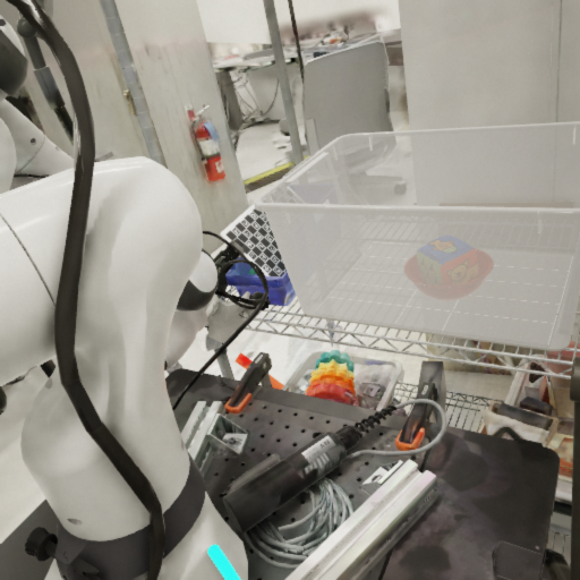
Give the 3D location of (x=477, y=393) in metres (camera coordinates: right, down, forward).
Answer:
(0.618, 0.341, 1.802)

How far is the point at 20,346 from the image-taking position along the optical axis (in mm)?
318

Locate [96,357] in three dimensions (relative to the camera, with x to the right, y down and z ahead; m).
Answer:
(-0.130, 0.045, 0.368)

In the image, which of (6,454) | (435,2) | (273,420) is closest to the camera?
(273,420)

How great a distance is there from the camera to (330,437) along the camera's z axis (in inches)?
25.36

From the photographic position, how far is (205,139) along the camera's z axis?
9.631ft

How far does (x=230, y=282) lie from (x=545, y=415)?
0.753m

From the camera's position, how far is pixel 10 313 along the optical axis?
30.7cm

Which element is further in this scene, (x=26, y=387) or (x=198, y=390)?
(x=26, y=387)

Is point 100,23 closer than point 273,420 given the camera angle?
No

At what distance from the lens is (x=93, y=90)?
2.652 metres

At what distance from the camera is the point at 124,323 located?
1.172 feet

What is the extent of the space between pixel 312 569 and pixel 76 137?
43.9 centimetres

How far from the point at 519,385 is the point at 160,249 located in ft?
4.107

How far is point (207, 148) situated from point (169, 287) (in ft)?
8.901

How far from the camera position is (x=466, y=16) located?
5.511 feet

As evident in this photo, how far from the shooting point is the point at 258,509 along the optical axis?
59.1 centimetres
